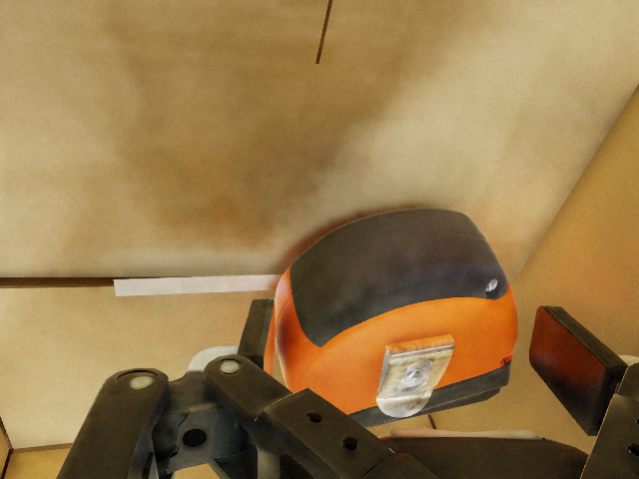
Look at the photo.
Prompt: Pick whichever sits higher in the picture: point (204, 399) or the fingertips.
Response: the fingertips

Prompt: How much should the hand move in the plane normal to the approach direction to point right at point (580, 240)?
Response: 6.5cm to the right, then 2.4cm up

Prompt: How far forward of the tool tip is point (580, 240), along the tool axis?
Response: 0.6cm

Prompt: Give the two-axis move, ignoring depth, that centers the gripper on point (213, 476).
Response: 7.5cm to the left, then 9.1cm down

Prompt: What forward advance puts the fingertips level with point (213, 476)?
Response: 1.8cm

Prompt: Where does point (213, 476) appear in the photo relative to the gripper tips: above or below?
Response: below

